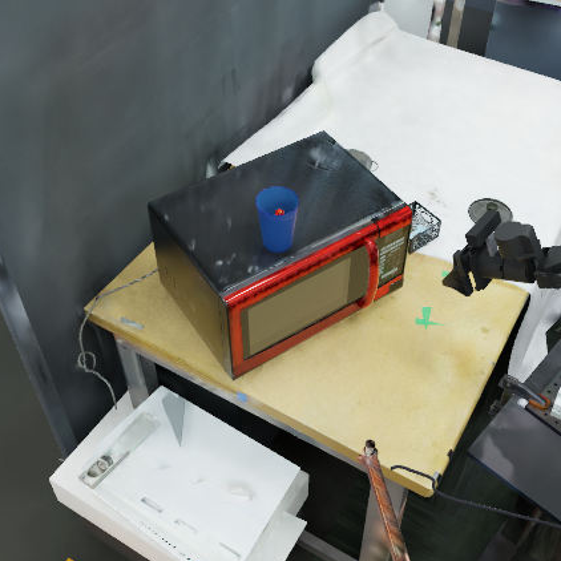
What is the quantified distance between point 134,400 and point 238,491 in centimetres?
44.2

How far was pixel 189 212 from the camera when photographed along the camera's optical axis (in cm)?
165.2

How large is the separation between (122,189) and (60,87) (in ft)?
1.21

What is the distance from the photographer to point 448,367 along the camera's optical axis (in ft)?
5.67

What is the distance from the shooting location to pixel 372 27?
101.90 inches

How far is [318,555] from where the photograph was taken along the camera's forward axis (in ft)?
6.96

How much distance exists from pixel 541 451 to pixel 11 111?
47.88 inches

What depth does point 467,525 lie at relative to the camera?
88.36 inches

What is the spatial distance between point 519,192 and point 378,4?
1031mm

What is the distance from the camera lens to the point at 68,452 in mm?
2117

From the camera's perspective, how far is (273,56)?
86.89 inches

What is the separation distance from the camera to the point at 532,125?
2332 millimetres

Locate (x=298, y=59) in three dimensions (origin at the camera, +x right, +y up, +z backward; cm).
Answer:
(5.9, 70.7, -235.2)

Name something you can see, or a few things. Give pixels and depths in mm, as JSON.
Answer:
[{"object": "blue plastic cup", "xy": [267, 200], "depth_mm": 1541}]

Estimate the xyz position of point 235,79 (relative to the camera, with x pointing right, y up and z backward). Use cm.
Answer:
(-12.2, 56.6, -208.0)
